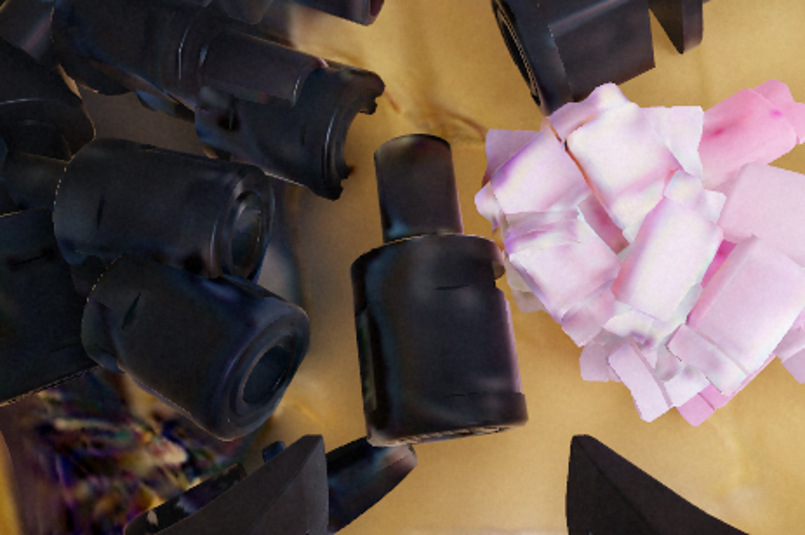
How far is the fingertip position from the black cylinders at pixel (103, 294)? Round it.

7 centimeters from the fingertips.

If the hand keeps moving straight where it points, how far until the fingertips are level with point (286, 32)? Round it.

Approximately 8 centimeters.

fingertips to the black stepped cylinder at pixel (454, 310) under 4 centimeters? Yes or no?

yes

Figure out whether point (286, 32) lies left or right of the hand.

Point (286, 32)? left.

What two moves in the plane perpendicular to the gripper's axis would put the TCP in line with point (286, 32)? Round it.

Move the gripper 3 centimeters to the left and 6 centimeters up.

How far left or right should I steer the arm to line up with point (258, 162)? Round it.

That's 4 centimeters to the left.

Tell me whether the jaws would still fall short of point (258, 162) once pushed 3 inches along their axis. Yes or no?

no

